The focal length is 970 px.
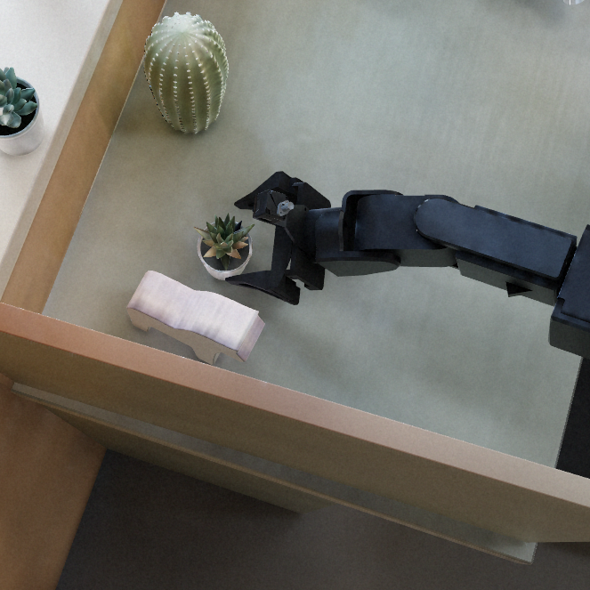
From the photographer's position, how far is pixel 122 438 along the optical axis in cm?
133.1

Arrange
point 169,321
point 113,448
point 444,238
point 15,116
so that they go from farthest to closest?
point 113,448 > point 169,321 > point 444,238 > point 15,116

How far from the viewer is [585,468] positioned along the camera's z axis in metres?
1.579

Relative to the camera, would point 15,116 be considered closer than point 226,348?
Yes

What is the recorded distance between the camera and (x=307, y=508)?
1.538 m

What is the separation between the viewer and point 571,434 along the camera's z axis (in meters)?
1.591

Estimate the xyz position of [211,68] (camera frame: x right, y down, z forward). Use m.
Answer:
(-0.087, -0.235, 1.006)

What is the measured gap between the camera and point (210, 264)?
1063 mm

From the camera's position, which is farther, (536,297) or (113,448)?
(113,448)

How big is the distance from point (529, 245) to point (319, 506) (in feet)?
2.041

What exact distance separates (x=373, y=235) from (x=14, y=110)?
35.7 centimetres

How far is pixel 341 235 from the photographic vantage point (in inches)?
38.34

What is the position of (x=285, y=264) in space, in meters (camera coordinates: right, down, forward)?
(-0.010, -0.031, 0.998)

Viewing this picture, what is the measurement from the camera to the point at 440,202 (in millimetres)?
939

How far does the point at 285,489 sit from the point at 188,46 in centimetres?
58.9

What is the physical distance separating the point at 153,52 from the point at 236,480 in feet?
2.196

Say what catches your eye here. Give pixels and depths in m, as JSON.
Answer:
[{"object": "small potted succulent", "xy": [219, 253], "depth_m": 1.035}]

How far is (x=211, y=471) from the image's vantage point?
1.402m
